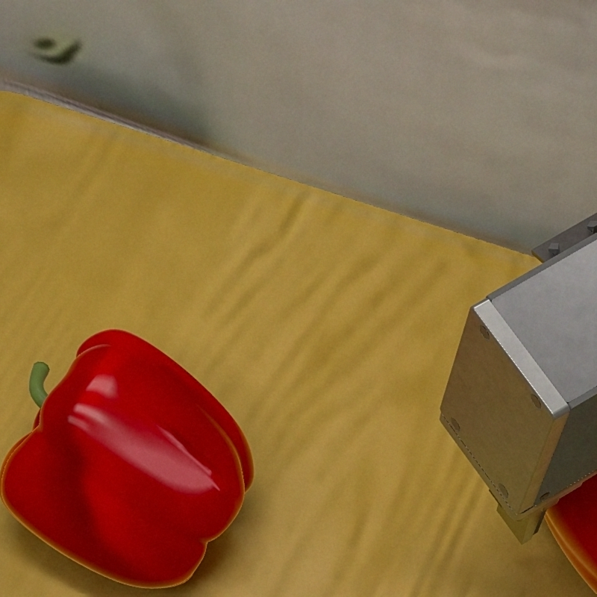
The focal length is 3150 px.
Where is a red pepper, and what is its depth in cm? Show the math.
Pixel: (146, 429)
Edge pixels: (29, 391), (220, 534)
Size in pixels = √((220 − 29)² + (534 − 391)²) = 239 px
Physical size ≈ 8.6 cm
Depth = focal length × physical size / size in pixels = 3150 × 8.6 / 239 = 113.3 cm
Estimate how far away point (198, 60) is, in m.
1.23
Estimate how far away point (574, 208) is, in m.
1.18
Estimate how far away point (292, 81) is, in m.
1.20
